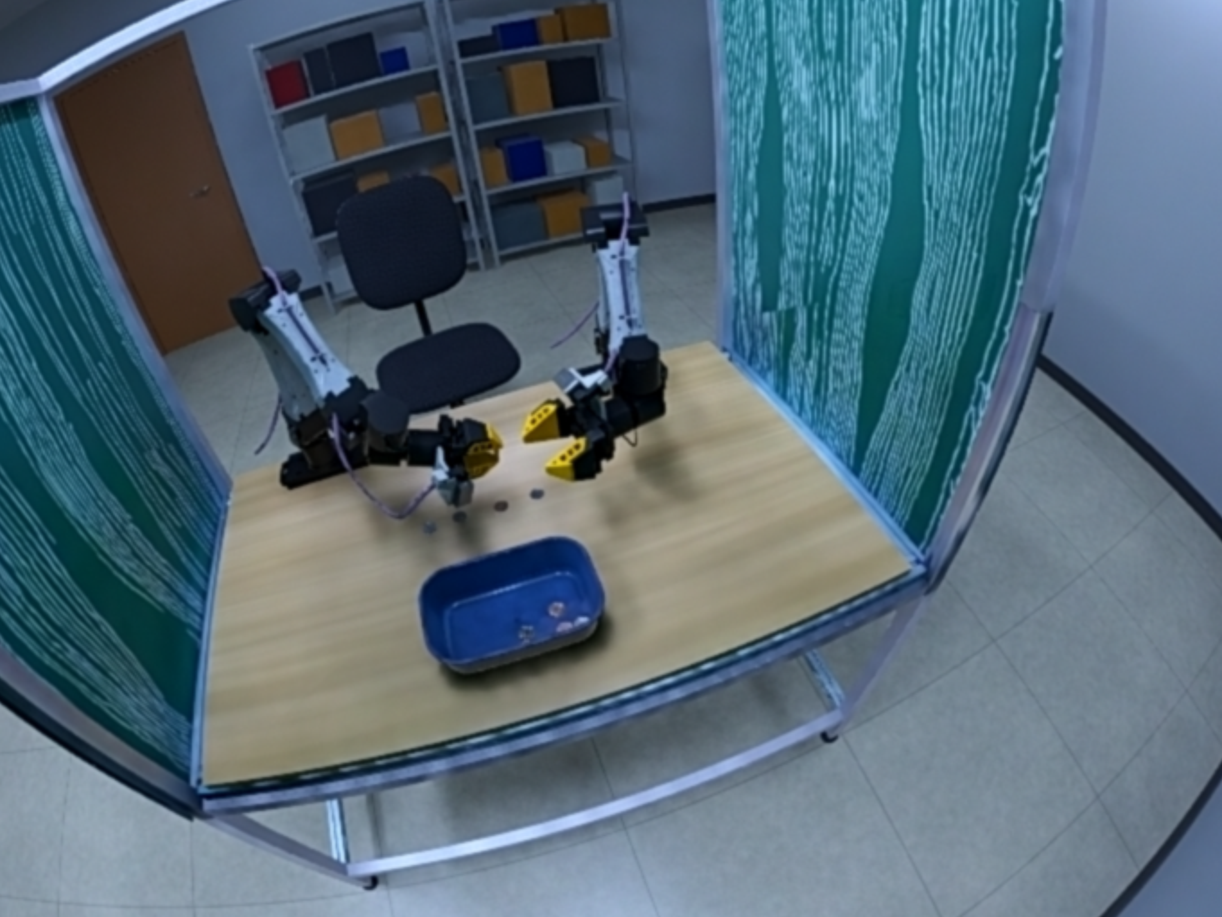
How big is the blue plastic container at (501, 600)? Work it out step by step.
Physical span ≈ 24.6 cm
Edges: (423, 630), (599, 578)
Span in pixels = √((599 − 423)² + (630 − 578)²) = 184 px
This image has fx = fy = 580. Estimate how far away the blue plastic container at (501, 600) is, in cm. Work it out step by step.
Depth = focal length × physical span / span in pixels = 580 × 24.6 / 184 = 77.5 cm
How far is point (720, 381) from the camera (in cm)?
116.2
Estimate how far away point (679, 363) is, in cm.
122.8
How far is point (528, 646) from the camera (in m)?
0.71
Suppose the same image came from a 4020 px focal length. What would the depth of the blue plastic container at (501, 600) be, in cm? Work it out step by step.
Depth = focal length × physical span / span in pixels = 4020 × 24.6 / 184 = 537.5 cm
